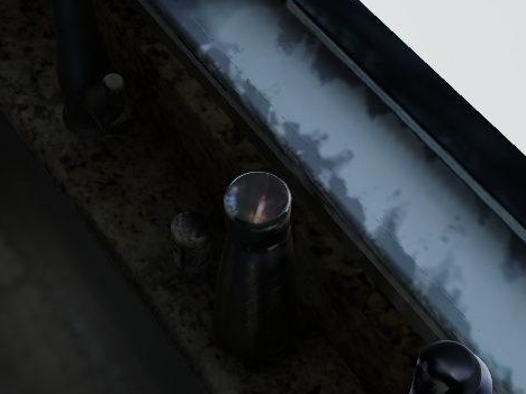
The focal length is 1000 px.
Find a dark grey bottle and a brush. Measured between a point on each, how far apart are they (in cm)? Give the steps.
Dark grey bottle: at (254, 229), depth ≈ 70.6 cm
Brush: at (452, 392), depth ≈ 51.0 cm
Gap across the image ≈ 12.8 cm
Depth gap = 70.6 - 51.0 = 19.6 cm
Straight-line distance = √(gap across the image² + depth gap²) = √(12.8² + 19.6²) = 23.4 cm
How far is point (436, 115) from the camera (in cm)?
73.2
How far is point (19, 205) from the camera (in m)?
1.171
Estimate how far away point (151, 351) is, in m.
0.953
